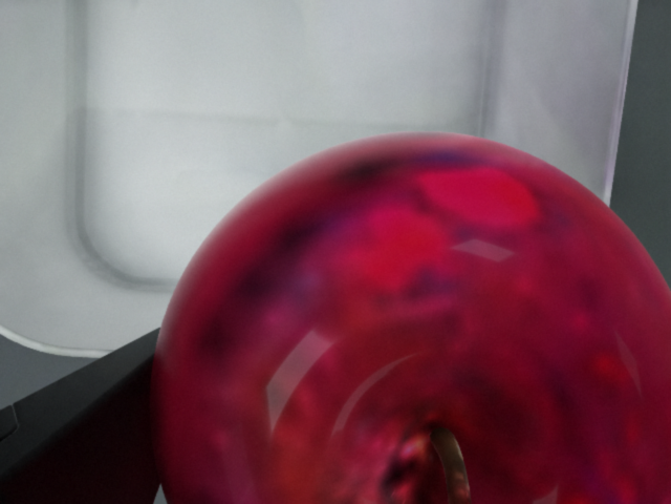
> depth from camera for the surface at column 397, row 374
approximately 6.9 cm
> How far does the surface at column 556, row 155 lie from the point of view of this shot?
approximately 21.2 cm
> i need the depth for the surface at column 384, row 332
approximately 6.7 cm
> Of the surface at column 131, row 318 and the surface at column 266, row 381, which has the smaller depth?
the surface at column 266, row 381
